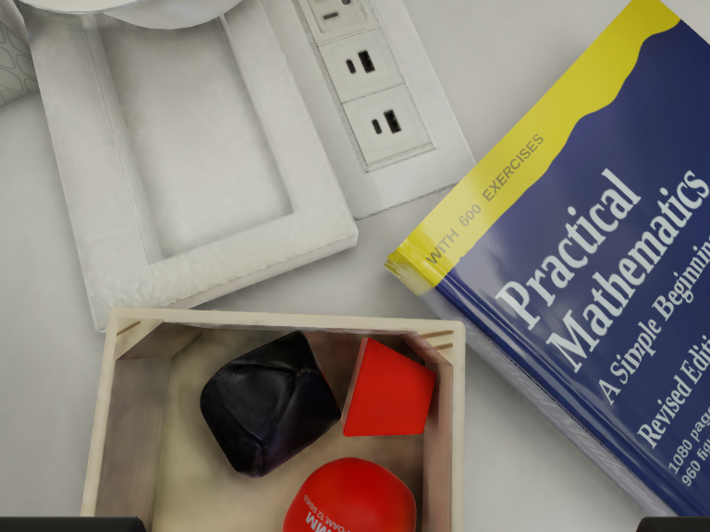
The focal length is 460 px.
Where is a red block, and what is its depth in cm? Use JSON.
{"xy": [378, 392], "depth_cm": 18.7}
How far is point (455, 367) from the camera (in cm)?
17.2
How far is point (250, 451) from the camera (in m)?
0.190
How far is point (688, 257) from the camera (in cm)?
20.4
